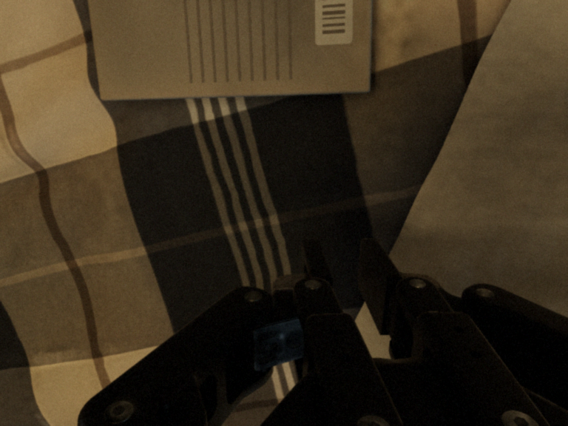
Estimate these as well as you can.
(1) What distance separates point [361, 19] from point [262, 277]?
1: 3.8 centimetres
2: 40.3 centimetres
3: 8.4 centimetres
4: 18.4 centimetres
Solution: 4
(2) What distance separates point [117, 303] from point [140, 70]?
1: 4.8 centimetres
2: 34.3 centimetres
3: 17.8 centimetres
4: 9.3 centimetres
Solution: 3
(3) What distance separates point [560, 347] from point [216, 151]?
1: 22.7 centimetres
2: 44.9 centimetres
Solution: 1
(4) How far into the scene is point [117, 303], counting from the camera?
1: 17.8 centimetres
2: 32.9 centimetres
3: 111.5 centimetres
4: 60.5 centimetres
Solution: 2
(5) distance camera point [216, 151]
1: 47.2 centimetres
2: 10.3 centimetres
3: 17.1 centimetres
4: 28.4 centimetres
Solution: 4
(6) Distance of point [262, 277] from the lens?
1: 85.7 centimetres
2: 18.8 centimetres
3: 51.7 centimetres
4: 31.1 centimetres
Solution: 4
